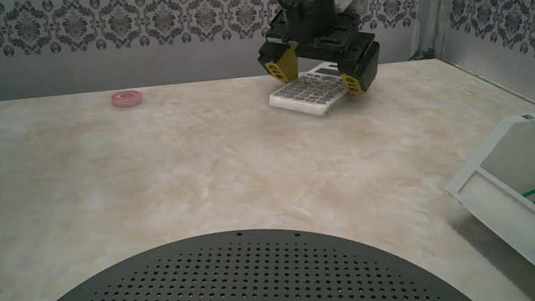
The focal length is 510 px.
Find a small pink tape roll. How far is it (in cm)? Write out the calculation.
Position in the image: (132, 99)
Opposite edges: (111, 98), (143, 98)
Apparent size = 143 - 111 = 32 px
Physical size ≈ 3.7 cm
Depth = focal length · physical size / apparent size = 510 · 3.7 / 32 = 59.0 cm
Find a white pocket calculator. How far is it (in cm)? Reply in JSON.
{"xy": [301, 96], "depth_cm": 59.2}
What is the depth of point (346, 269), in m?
0.236
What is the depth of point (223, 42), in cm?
76.3
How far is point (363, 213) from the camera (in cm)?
39.8
